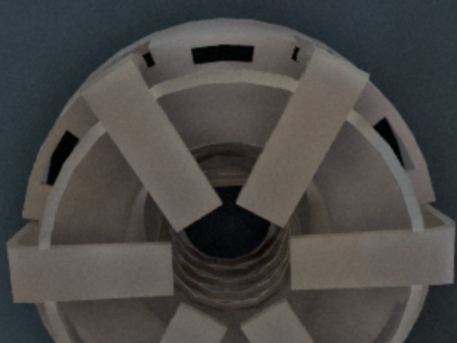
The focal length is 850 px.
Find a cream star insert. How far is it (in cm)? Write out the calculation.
Location: (285, 174)
Opposite edges: (9, 261), (455, 238)
Apparent size = √((455 − 9)² + (261 − 238)²) = 447 px
Physical size ≈ 6.2 cm
Distance = focal length × physical size ÷ apparent size = 850 × 6.2 ÷ 447 = 11.8 cm
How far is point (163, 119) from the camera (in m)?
0.11
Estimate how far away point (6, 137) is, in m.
0.14
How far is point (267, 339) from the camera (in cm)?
12.2
